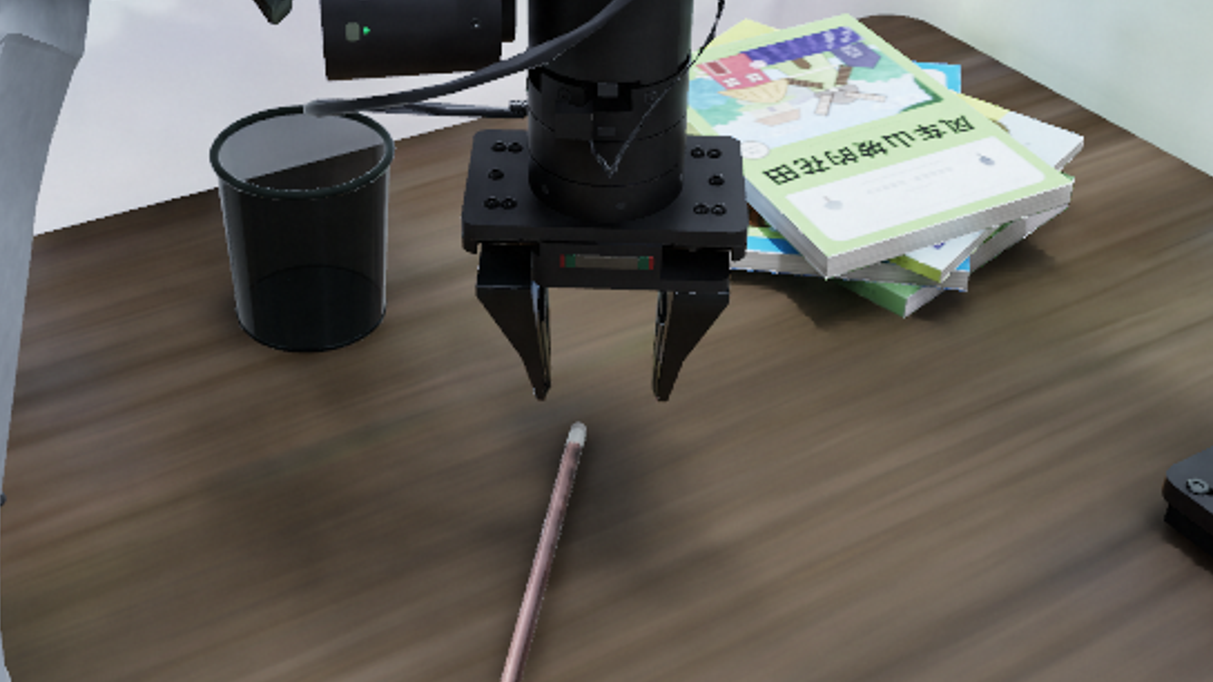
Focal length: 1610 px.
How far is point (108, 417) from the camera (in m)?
0.755
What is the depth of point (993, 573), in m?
0.682
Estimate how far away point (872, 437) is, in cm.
75.7
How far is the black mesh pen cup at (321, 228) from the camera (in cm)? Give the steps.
Physical size ≈ 7.8 cm
Endpoints: (225, 228), (387, 228)
Size in pixels = 387 − 225 = 162 px
Depth = focal length × physical size / size in pixels = 1610 × 7.8 / 162 = 77.5 cm
